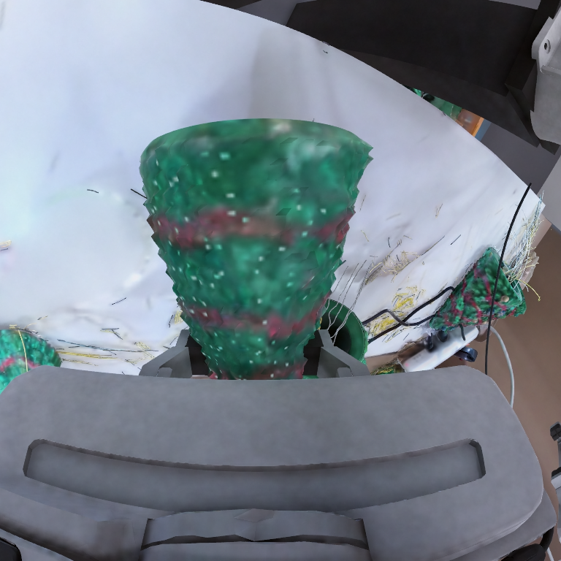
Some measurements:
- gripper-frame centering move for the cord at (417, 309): 0.252m right / 0.127m down
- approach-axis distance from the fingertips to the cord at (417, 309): 0.246m
